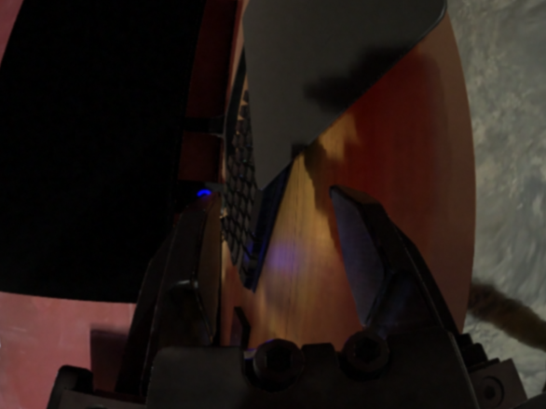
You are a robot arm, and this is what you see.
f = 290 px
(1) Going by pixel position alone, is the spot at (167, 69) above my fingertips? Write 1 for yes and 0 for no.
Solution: 1
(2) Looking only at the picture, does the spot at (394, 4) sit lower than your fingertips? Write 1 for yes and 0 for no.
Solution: 0
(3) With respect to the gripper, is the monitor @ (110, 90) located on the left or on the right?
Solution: left
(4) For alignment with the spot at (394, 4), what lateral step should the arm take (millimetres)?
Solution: 60 mm right
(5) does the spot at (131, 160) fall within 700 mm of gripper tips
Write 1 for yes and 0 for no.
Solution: 1
